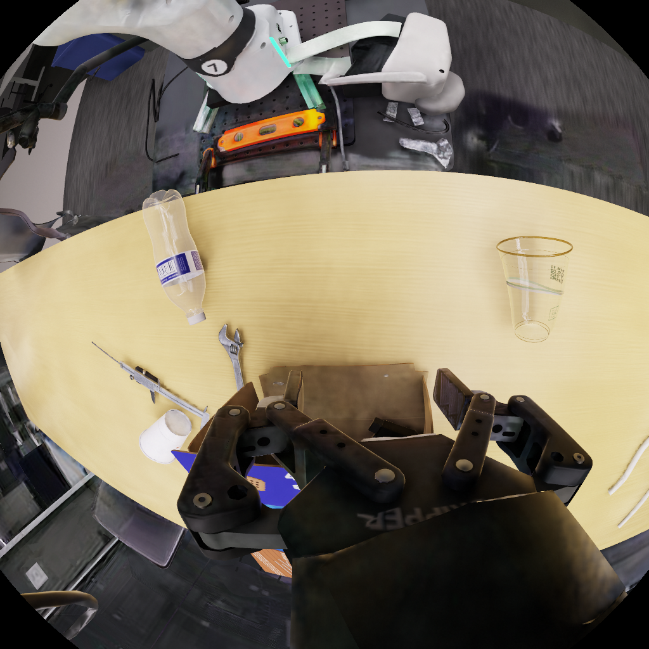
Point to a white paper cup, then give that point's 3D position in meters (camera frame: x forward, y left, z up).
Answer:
(178,422), at (0.461, 0.278, -0.186)

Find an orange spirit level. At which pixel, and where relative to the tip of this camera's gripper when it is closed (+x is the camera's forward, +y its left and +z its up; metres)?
(252,138), offset (0.214, 0.148, 0.342)

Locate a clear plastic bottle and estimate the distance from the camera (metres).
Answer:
(165, 241), 0.320 metres

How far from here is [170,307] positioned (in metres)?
0.420

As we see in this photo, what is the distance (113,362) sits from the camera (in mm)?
508

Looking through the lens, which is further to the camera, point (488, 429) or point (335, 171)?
point (335, 171)

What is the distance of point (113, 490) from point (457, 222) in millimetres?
1455

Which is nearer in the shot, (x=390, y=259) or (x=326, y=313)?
(x=390, y=259)

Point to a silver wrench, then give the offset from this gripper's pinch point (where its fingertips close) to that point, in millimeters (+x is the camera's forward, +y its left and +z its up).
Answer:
[226,341], offset (224, 172, 7)

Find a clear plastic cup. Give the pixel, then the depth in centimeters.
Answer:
(542,265), 20.8 centimeters

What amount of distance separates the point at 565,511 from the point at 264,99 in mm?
595

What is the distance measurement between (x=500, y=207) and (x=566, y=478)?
31.3 cm

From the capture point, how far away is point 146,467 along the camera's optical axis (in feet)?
1.990

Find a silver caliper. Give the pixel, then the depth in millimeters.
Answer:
(147,378), 470 millimeters

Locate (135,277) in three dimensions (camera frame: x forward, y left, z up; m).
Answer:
(0.425, 0.344, 0.085)

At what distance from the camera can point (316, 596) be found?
0.034 m

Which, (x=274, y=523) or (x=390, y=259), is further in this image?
(x=390, y=259)

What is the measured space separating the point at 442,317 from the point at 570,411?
286mm

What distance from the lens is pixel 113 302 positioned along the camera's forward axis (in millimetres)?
458

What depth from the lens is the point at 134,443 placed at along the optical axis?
1.916 ft

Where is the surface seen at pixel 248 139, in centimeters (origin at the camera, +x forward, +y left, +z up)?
(38.8, 12.7, 31.0)

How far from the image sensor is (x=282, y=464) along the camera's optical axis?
10.9 centimetres

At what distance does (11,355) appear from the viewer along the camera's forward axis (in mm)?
851
